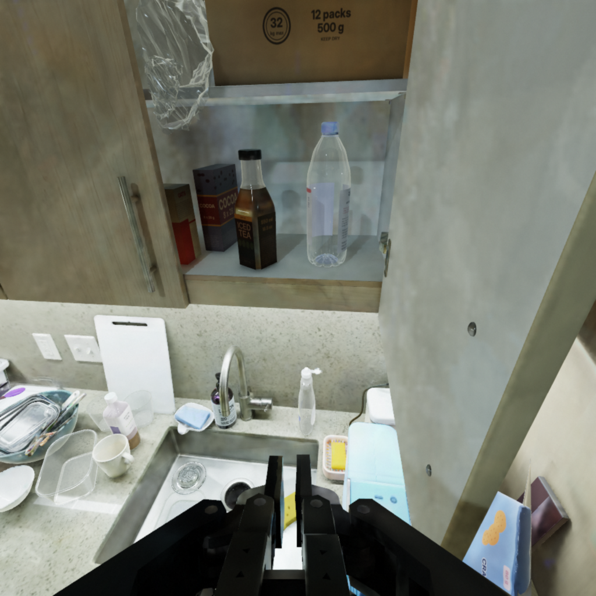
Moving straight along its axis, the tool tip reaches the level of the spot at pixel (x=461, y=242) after 31 millimeters.
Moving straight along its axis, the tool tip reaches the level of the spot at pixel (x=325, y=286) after 420 millimeters.
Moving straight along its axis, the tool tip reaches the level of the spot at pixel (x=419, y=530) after 89 millimeters.
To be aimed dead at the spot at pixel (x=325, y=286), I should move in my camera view up.
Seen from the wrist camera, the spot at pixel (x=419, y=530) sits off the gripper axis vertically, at 97 millimeters down.
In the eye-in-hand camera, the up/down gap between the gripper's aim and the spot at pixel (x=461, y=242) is 131 millimeters up.
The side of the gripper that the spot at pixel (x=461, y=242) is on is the right.
